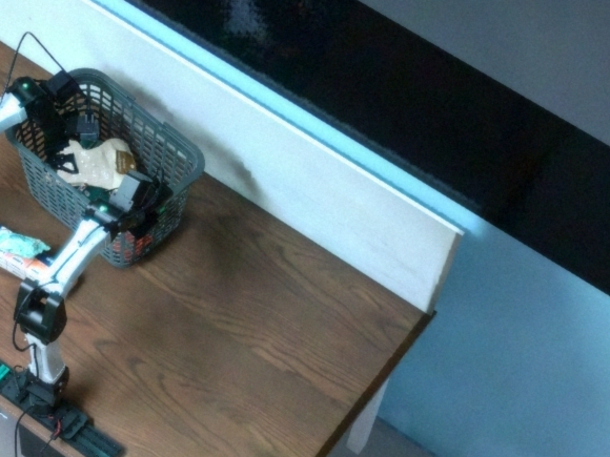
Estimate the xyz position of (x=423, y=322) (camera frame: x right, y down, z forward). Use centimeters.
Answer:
(29.1, 23.0, 343.0)

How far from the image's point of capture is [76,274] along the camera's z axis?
2.843 m

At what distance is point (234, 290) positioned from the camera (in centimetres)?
341.7

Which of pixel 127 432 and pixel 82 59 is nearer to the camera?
pixel 127 432

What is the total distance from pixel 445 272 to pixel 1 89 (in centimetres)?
128.9

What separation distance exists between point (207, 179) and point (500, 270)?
0.820m

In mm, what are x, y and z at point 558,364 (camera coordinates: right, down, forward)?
(613, 328, 3362)

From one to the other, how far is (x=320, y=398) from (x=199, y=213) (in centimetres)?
59.0

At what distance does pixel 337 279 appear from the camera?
3.469 m

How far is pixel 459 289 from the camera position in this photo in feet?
11.138

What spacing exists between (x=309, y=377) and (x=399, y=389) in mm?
647

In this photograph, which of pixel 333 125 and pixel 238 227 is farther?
pixel 238 227

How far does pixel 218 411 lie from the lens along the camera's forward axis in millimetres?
3231

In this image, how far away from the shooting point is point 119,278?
3.398 metres

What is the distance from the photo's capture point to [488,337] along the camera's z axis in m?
3.462

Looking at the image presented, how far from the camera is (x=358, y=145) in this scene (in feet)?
10.622
